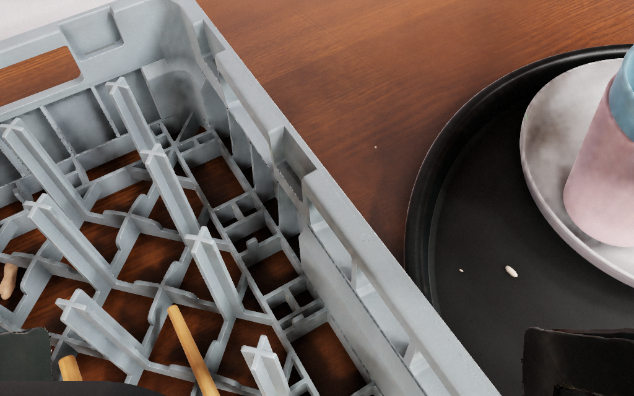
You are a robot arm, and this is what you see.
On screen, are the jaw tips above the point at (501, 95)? No
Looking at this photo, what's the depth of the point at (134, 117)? 0.275 m
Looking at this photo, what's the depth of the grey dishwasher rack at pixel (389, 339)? 0.210 m
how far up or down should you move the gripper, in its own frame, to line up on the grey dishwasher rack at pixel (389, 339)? Down by 0.040 m
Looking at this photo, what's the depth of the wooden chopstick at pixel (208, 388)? 0.229 m
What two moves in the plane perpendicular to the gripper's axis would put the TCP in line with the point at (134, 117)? Left by 0.094 m, then up by 0.054 m
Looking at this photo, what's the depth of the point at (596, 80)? 0.360 m
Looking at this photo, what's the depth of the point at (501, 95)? 0.348 m
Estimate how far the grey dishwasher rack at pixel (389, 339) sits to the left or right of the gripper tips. Right by 0.036 m
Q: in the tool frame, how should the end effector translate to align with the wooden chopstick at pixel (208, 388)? Left by 0.043 m, then down by 0.070 m
